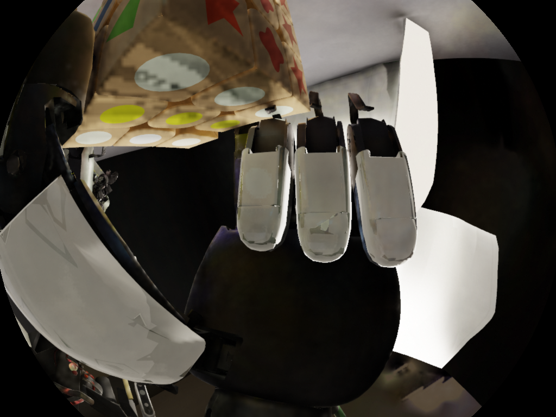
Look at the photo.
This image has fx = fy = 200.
In this photo, of the surface at (413, 143) and the surface at (256, 320), the more distant one is the surface at (413, 143).
The surface at (199, 99) sits 0.054 meters from the camera.
The surface at (263, 351) and the surface at (348, 250) differ in depth, and the closer of them is the surface at (263, 351).
From the lens, the surface at (233, 307) is about 0.064 meters away.
The distance from the camera to the surface at (168, 119) is 0.066 meters.
Between the surface at (233, 307) and the surface at (256, 320), the distance is 0.010 meters.
